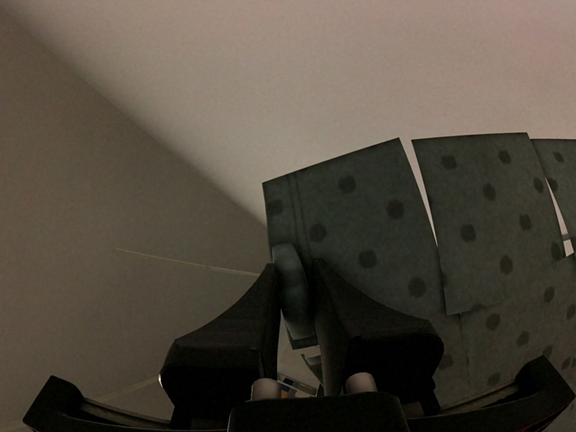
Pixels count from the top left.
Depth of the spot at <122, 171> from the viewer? About 1293 millimetres.
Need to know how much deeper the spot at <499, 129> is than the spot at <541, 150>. 254 millimetres farther.
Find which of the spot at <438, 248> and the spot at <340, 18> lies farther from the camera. I think the spot at <340, 18>.
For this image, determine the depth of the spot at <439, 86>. I'd estimate 356 millimetres.
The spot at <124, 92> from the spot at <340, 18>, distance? That's roughly 949 millimetres.
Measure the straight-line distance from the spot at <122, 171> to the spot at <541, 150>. approx 1608 millimetres
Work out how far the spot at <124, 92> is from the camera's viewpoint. Close to 875 millimetres.
